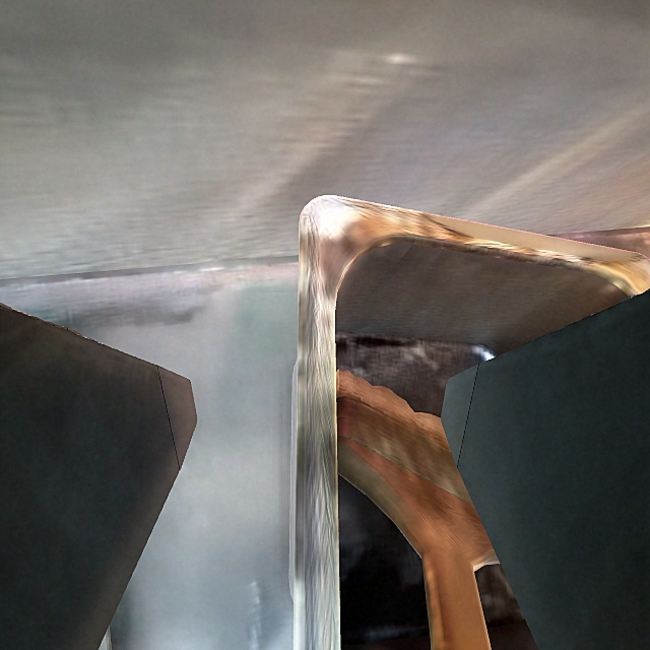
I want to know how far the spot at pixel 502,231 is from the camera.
Somewhere near 6.4 inches.
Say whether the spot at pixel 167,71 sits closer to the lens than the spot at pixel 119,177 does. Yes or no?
yes
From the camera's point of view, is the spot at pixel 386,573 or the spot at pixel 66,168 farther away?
The spot at pixel 386,573, I'd say.
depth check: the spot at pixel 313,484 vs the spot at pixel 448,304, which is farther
Looks like the spot at pixel 448,304.
